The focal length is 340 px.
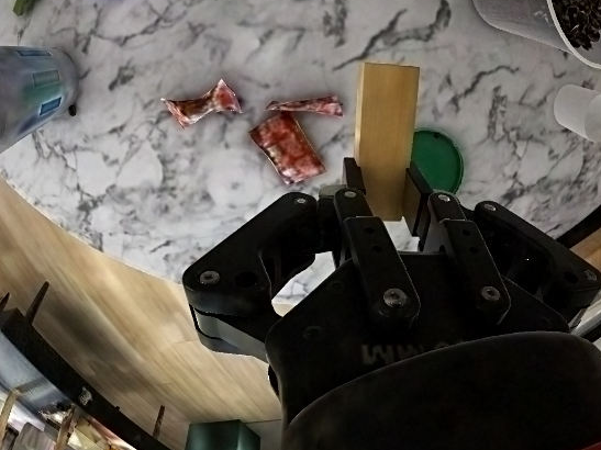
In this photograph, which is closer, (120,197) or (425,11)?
(425,11)

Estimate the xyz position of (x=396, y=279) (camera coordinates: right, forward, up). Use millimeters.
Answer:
(23, 81, -13)

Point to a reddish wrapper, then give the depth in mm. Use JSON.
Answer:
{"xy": [276, 132], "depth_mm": 268}

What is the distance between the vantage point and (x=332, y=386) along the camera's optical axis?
6.3 cm

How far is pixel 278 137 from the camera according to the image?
26.9cm

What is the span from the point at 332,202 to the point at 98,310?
1687 mm

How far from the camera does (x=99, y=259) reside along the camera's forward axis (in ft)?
4.164

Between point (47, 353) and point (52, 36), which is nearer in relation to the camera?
point (52, 36)

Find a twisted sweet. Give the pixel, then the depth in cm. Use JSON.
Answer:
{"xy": [192, 112], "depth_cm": 24.5}

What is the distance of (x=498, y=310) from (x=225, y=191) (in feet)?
0.870

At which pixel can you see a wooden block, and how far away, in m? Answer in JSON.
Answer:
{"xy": [392, 149], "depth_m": 0.149}

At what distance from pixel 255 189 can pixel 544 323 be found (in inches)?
10.25

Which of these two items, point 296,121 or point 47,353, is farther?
point 47,353

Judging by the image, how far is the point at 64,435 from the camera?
3.633 ft

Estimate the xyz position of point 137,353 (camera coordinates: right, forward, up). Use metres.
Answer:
(-0.862, 1.591, -0.690)

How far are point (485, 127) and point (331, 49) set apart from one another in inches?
6.17

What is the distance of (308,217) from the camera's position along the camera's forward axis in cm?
11.8

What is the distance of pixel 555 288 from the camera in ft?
0.272

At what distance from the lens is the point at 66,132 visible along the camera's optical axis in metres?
0.267

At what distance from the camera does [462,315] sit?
0.255 ft
